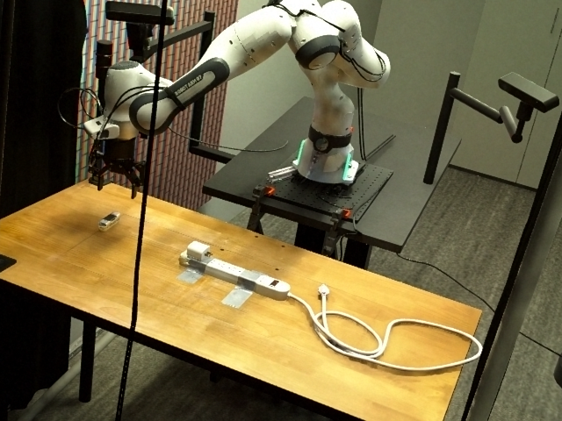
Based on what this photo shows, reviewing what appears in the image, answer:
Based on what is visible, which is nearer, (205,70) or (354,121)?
(205,70)

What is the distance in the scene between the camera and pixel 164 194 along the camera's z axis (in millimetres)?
3158

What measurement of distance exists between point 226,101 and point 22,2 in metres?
1.574

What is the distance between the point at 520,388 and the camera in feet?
10.235

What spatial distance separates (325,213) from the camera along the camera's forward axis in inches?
89.79

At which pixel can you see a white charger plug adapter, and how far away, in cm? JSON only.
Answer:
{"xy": [199, 251], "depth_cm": 201.4}

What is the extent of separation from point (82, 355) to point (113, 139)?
34.38 inches

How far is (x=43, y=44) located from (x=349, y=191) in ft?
3.095

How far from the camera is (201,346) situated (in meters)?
1.752

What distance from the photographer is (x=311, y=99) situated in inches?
127.26

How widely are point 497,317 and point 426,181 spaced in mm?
1096

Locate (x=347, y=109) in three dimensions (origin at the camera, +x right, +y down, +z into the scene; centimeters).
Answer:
(18.3, -28.0, 228.9)

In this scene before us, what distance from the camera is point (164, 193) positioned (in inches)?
124.25

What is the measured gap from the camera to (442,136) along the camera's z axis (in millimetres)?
2540

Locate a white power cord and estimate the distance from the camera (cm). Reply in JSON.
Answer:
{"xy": [378, 353], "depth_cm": 182.0}

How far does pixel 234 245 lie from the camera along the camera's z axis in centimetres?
218.9

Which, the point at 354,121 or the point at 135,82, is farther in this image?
the point at 354,121

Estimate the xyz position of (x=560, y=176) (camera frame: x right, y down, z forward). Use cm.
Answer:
(41.3, -5.0, 122.7)

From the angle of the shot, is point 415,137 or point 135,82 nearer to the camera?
point 135,82
